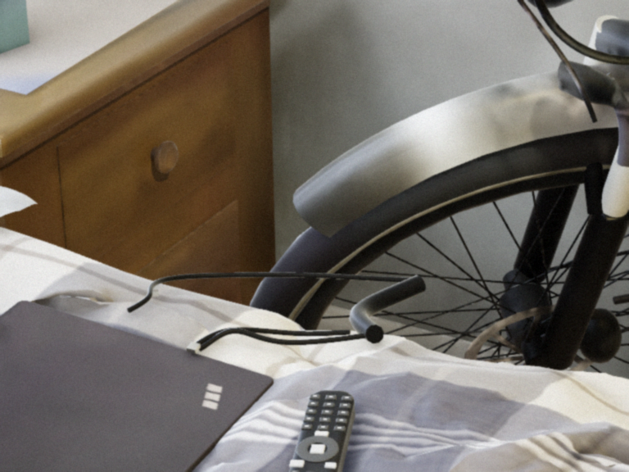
Checking the point at (330,235) against the point at (391,10), the one with less depth is the point at (330,235).
The range from the camera to the black tv remote at pixel (321,411) is 1.3 m.
The wooden nightstand at pixel (181,117) lies at roughly 2.3 m from the camera.
Between the wooden nightstand at pixel (181,117) and the point at (512,17), the distance is 0.4 m.
In the depth comparison of the bike at pixel (401,195) and the point at (535,56), the closer one is the bike at pixel (401,195).
Between the point at (512,17) and the point at (332,267), the more distant from the lens is the point at (512,17).
The point at (184,39) lies at roughly 2.2 m from the camera.
